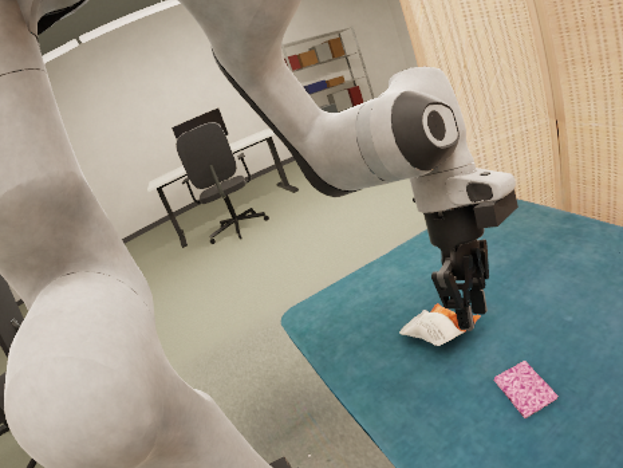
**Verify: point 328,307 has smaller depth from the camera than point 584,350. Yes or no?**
No.

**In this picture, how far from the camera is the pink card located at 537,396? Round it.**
About 41 cm from the camera.

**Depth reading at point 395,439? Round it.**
46 cm or so.

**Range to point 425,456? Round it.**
About 41 cm.

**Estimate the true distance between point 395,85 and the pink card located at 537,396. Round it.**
It comes to 44 cm.

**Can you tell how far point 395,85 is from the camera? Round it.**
That's 40 cm.

